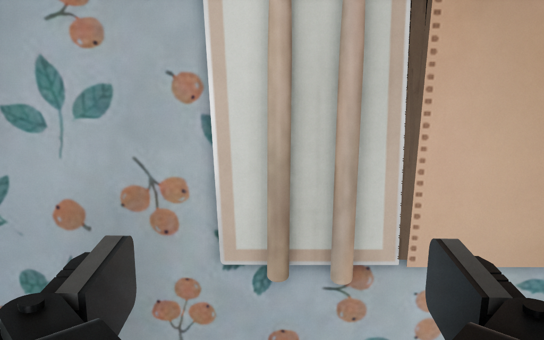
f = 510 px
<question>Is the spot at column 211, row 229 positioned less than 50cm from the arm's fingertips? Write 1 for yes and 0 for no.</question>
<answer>1</answer>
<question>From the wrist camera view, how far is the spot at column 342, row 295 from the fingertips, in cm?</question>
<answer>Something like 26.7cm.</answer>
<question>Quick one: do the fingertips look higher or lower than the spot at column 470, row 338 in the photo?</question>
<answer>In the photo, the fingertips appear higher than the spot at column 470, row 338.</answer>
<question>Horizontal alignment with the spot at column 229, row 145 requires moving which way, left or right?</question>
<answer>Pretty sure it's left.</answer>
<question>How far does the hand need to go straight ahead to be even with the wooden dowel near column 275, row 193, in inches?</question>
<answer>I'd say 7.9in.</answer>
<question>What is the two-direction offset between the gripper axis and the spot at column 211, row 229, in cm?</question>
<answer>In the gripper's frame, pointing the fingers straight at the spot at column 211, row 229 calls for a shift of 5.1cm left and 7.7cm down.</answer>
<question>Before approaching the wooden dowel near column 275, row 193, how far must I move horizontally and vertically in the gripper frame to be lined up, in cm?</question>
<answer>It's 0.2cm left and 4.0cm down in the gripper's frame.</answer>
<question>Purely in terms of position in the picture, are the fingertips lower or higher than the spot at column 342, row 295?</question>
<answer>In the picture, the fingertips appear higher than the spot at column 342, row 295.</answer>
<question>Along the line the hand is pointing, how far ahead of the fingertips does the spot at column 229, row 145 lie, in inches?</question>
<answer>About 8.5in along the axis.</answer>
